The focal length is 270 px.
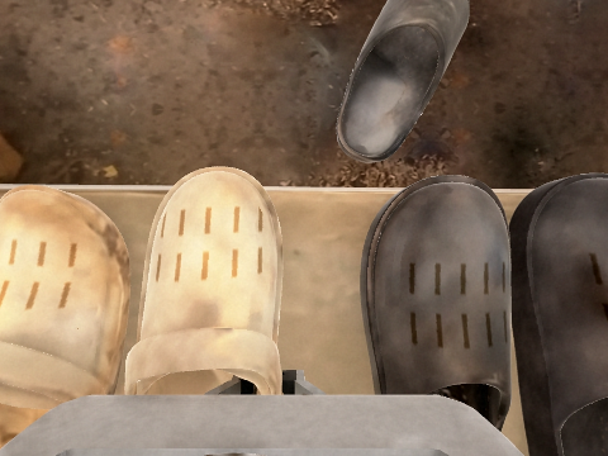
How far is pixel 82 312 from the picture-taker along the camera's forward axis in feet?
0.594

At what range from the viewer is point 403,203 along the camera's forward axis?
0.702 ft

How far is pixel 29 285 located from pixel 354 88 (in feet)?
1.236

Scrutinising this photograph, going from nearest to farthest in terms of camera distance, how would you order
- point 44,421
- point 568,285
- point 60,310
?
point 44,421 → point 60,310 → point 568,285

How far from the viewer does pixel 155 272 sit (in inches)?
6.39

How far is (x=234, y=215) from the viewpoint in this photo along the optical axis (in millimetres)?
165

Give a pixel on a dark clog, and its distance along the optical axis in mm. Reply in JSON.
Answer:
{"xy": [412, 300], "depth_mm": 194}

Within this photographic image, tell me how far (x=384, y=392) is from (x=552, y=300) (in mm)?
143

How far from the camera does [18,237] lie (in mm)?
171

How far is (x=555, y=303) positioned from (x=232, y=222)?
0.243m

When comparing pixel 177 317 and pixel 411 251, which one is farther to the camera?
pixel 411 251

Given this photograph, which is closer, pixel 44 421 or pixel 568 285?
pixel 44 421

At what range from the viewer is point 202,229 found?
0.158 meters

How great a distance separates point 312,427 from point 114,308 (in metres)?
0.175

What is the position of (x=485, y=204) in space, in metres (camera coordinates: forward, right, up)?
(0.201, 0.130, 0.017)

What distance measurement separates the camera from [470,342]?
0.610 feet

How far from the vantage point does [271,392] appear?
15.8cm

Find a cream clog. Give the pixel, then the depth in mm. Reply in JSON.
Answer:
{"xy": [237, 305], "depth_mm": 152}

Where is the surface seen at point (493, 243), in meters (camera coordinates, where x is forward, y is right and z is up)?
(0.198, 0.132, -0.011)

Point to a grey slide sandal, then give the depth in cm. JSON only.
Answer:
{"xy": [381, 76], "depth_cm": 36.2}
